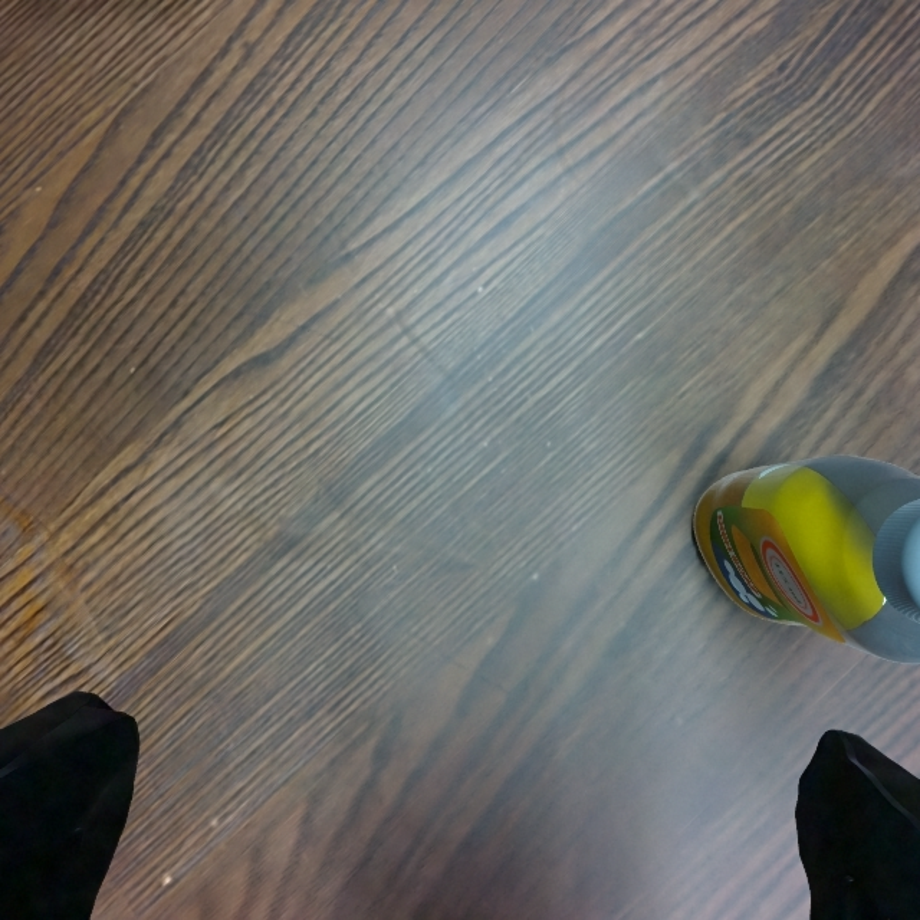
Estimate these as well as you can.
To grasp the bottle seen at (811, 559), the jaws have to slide right.
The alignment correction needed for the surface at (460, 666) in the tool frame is 0.006 meters left and 0.149 meters down.
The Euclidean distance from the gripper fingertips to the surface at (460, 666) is 0.248 meters.
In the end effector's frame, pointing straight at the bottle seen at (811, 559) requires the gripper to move down.
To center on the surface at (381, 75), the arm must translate left.
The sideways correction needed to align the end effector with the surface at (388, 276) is 0.040 meters left.
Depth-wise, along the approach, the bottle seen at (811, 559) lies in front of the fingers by 0.115 meters.
